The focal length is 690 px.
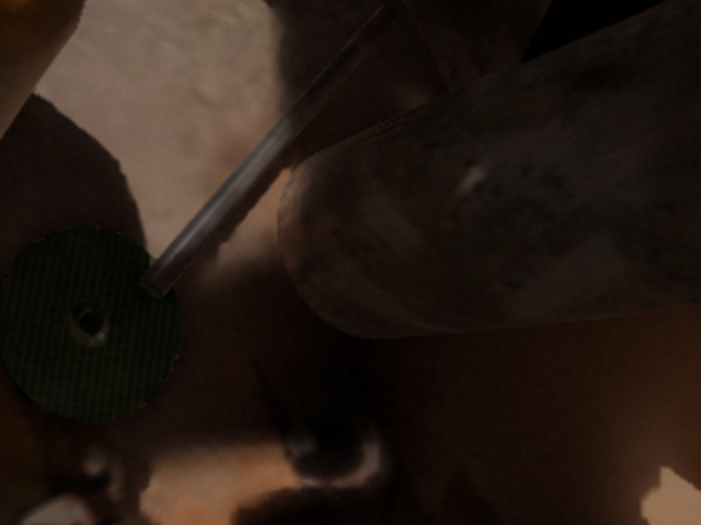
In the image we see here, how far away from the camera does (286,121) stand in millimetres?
306

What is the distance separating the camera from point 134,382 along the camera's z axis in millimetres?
247

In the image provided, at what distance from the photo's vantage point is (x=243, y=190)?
284 millimetres

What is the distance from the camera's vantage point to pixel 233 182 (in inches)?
11.13

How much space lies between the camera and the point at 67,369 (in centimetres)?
23.4

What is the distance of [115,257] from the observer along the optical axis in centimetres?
25.4

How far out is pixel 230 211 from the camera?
0.918 feet
